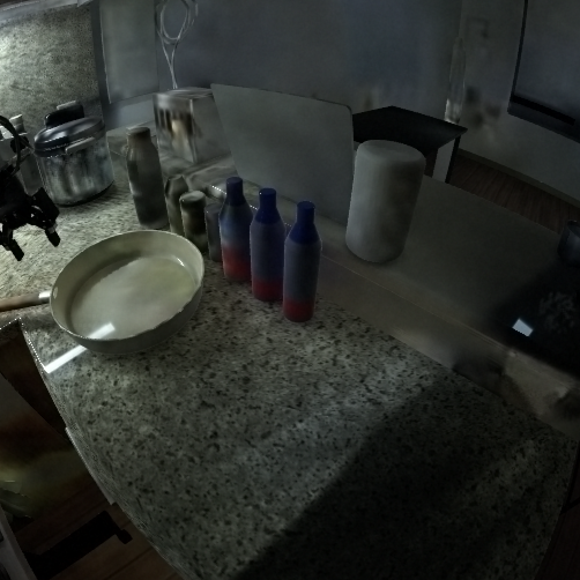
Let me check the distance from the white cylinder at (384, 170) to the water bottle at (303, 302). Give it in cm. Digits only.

23.3

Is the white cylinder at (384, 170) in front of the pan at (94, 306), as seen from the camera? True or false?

True.

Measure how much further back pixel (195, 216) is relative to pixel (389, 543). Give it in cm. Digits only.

31.1

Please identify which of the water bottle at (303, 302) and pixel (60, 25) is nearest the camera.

water bottle at (303, 302)

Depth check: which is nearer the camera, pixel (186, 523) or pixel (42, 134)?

pixel (186, 523)

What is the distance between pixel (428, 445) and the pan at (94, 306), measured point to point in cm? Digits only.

58.3

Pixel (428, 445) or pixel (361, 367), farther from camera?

pixel (361, 367)

